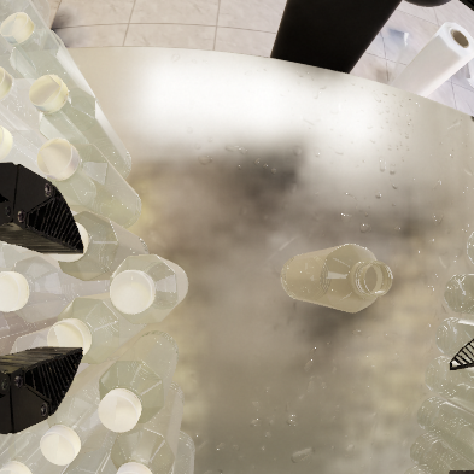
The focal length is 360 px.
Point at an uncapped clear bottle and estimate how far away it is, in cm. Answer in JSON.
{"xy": [347, 275], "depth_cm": 26.0}
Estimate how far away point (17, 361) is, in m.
0.14
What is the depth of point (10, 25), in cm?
22.7
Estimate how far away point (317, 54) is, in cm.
51.4
